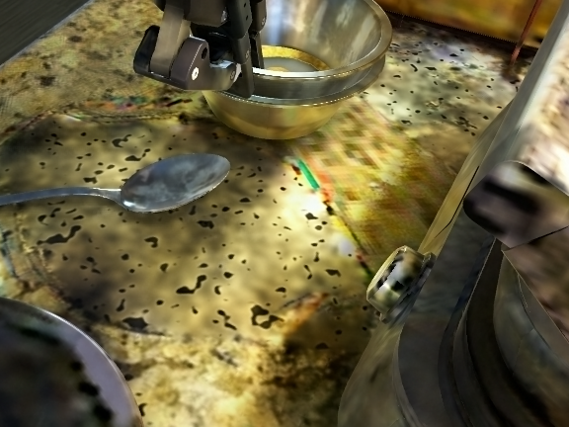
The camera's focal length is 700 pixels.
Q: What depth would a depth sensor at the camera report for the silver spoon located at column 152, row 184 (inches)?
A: Roughly 16.0 inches.
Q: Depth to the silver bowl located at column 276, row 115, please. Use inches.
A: 16.6 inches or so.
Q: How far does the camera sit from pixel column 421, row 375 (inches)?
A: That's 9.9 inches.
